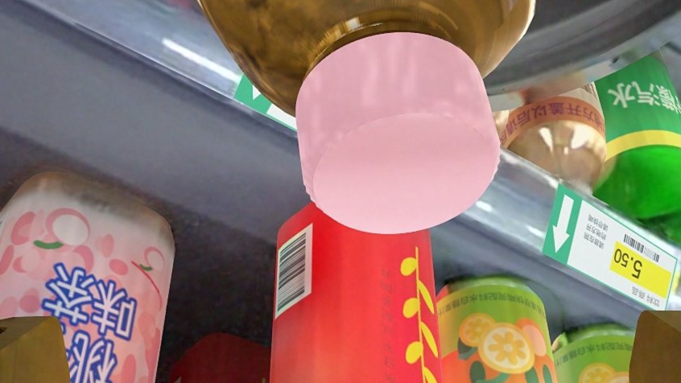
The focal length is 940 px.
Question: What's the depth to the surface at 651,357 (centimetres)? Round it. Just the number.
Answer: 13

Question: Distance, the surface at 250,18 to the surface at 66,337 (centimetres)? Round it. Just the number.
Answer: 24

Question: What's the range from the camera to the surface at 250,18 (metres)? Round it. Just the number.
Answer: 0.20

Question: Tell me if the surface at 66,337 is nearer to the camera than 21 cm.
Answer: no

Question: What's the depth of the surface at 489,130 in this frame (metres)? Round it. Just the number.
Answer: 0.18

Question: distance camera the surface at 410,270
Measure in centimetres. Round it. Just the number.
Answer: 44

